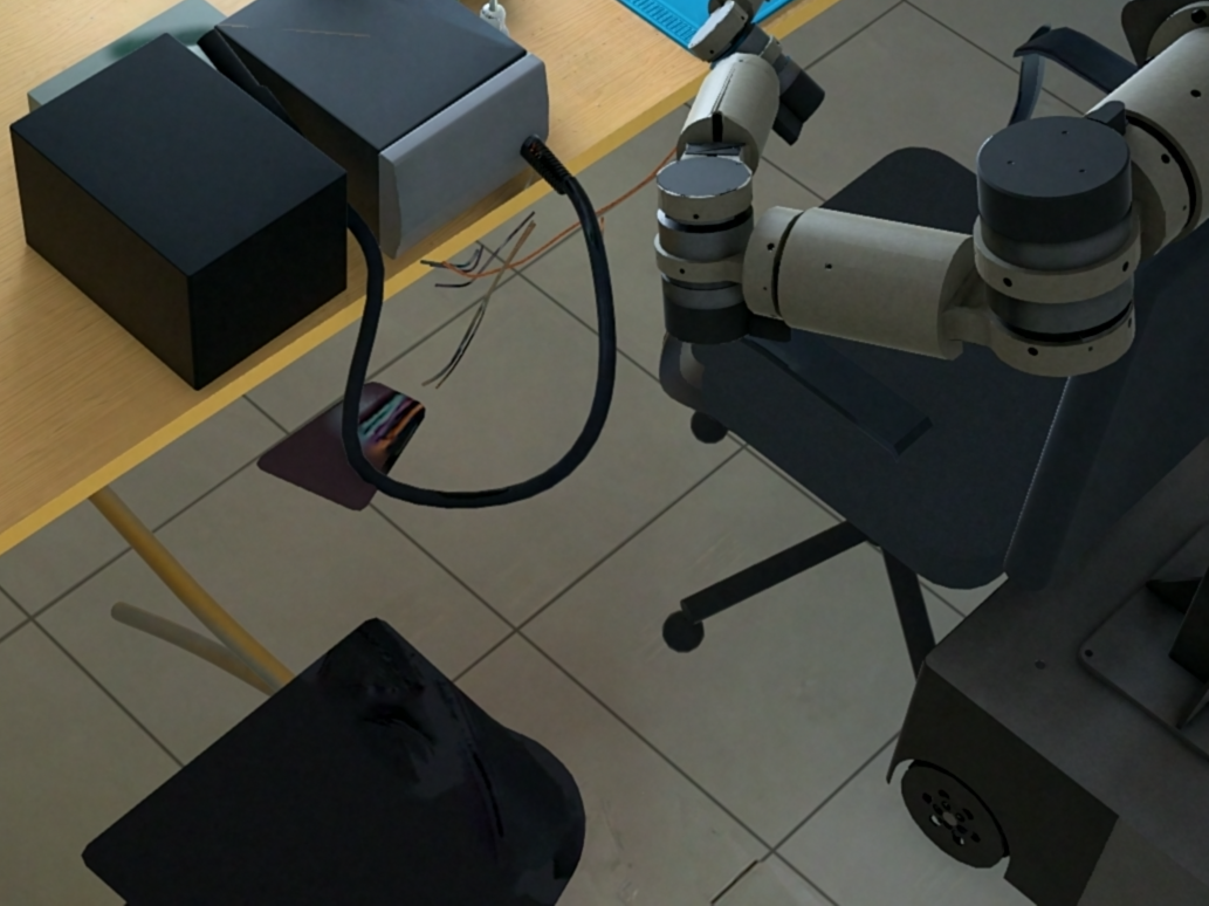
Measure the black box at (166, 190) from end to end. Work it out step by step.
True span ≈ 29.1 cm
Endpoints: (58, 96), (309, 314)
Span in the image = √((309 − 58)² + (314 − 96)²) = 332 px
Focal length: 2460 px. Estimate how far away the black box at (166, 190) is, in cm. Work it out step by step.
Distance = focal length × true span ÷ span in the image = 2460 × 29.1 ÷ 332 = 215.6 cm
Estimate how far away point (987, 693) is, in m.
2.541
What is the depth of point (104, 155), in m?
2.116
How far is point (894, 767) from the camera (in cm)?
271.2
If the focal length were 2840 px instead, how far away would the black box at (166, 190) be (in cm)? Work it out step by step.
Distance = focal length × true span ÷ span in the image = 2840 × 29.1 ÷ 332 = 248.9 cm
